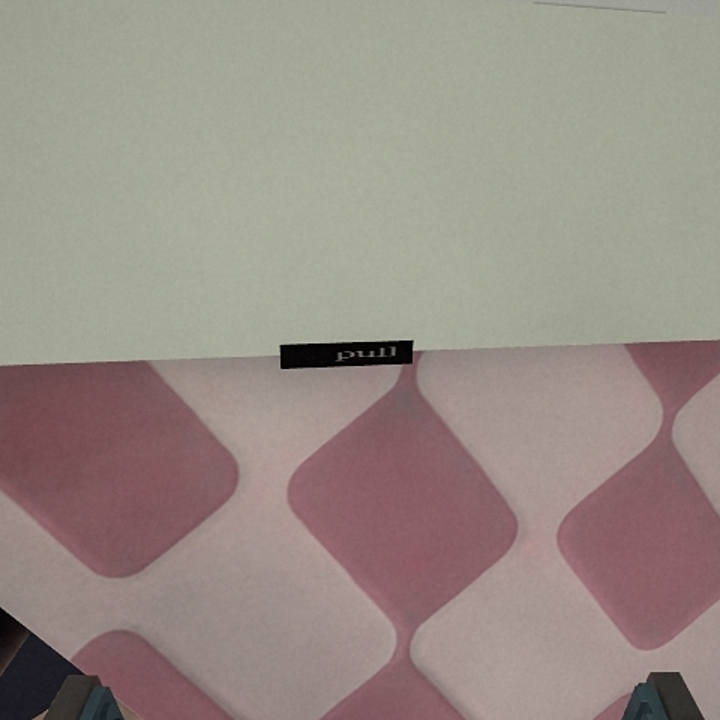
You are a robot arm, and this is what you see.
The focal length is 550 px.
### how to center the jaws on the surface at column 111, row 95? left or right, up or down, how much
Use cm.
left 5.9 centimeters; up 9.0 centimeters

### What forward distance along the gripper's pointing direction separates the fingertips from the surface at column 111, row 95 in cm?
~7.0 centimeters

